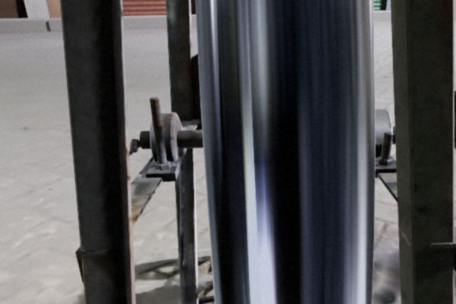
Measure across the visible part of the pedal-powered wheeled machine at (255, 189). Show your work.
True span ≈ 22.6 cm
Endpoints: (75, 189), (454, 189)
Apparent span = 454 − 75 = 379 px
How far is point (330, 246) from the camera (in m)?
0.111
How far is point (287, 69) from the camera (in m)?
0.101
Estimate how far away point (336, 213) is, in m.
0.107
